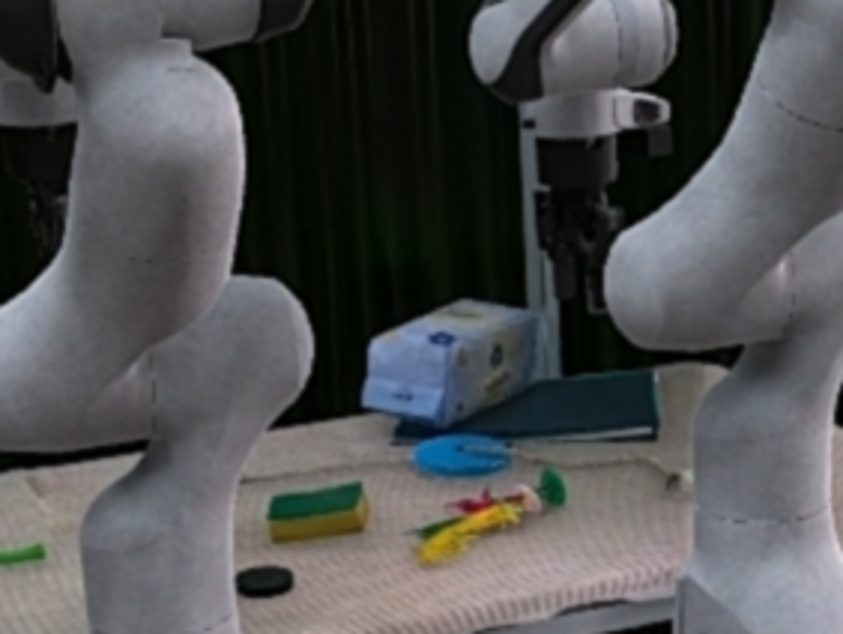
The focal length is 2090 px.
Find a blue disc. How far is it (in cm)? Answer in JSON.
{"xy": [440, 462], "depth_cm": 223.1}
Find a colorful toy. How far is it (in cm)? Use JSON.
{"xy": [431, 548], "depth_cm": 200.6}
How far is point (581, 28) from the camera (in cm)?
178.8
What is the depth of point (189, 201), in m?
1.278
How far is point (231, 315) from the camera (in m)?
1.473
